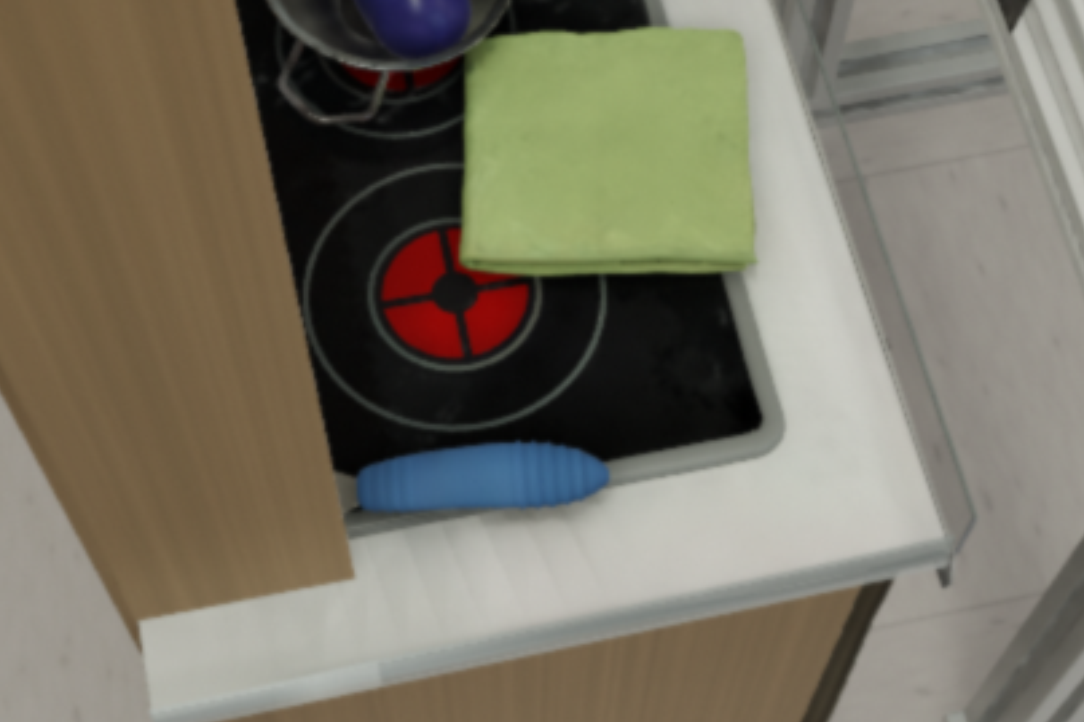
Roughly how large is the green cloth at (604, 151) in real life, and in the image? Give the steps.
Real size ≈ 10.3 cm
Edges: (464, 154), (747, 149)
Apparent size = √((747 − 464)² + (154 − 149)²) = 283 px
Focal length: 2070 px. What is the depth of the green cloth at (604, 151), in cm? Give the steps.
Depth = focal length × real size ÷ apparent size = 2070 × 10.3 ÷ 283 = 75.3 cm
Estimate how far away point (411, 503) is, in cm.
68.8
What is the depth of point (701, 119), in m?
0.76
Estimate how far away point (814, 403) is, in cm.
72.5
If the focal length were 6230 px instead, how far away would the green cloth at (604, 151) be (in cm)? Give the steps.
Depth = focal length × real size ÷ apparent size = 6230 × 10.3 ÷ 283 = 226.7 cm
